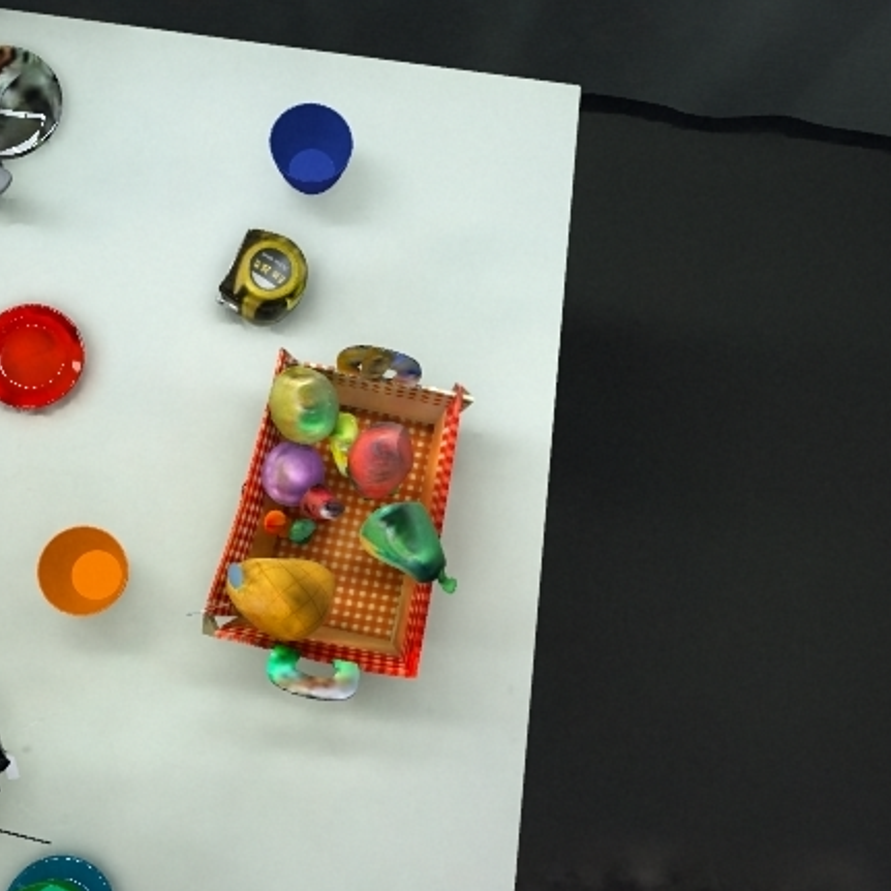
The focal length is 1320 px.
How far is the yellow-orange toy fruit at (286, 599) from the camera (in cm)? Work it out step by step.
Actual size ≈ 8.5 cm
Endpoints: (232, 599), (332, 599)
Size in the image = 332 − 232 = 100 px
Distance = focal length × actual size ÷ size in the image = 1320 × 8.5 ÷ 100 = 112.2 cm
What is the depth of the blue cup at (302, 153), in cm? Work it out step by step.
Actual size ≈ 8.3 cm
Endpoints: (281, 175), (341, 115)
Size in the image = √((341 − 281)² + (175 − 115)²) = 85 px
Distance = focal length × actual size ÷ size in the image = 1320 × 8.3 ÷ 85 = 128.9 cm
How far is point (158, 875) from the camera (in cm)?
119.7
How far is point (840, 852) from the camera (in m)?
2.029
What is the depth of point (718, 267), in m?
2.151
